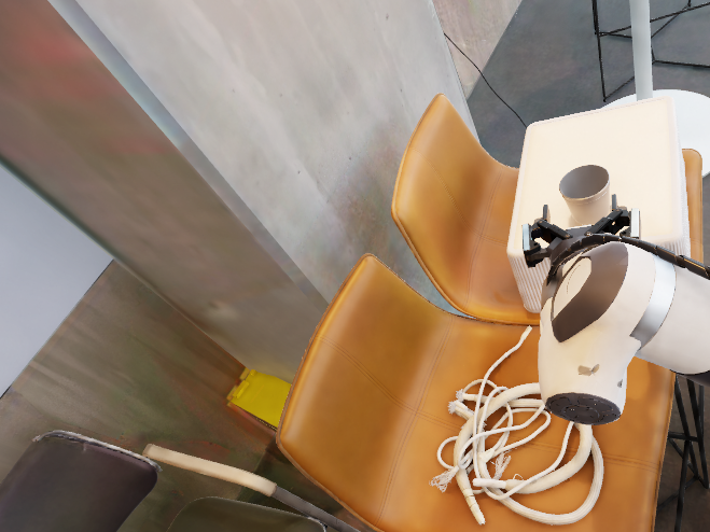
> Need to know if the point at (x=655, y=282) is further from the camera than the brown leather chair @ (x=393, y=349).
No.
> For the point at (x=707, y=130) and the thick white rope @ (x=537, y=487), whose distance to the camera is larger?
The point at (x=707, y=130).
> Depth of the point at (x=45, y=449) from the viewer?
About 121.0 cm.
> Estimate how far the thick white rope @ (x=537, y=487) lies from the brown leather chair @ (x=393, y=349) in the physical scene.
About 32.6 cm.
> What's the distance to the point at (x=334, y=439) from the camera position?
About 83.0 cm.
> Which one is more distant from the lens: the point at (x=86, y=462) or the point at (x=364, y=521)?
The point at (x=86, y=462).
